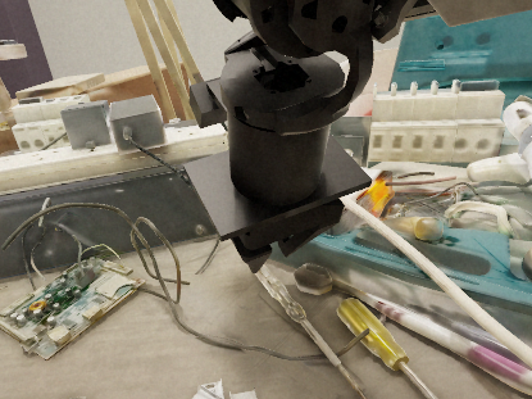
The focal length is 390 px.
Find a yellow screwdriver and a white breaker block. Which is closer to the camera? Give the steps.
Yellow screwdriver: at (349, 317), depth ≈ 28.2 cm
White breaker block: at (472, 131), depth ≈ 35.5 cm
Comparison: 28.2 < 35.5
Closer to the camera: yellow screwdriver
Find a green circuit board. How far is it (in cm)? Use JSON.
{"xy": [57, 318], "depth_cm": 34.1}
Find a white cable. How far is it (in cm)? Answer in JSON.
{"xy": [499, 334], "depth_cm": 21.5}
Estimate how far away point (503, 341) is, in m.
0.213
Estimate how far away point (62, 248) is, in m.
0.415
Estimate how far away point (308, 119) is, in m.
0.171
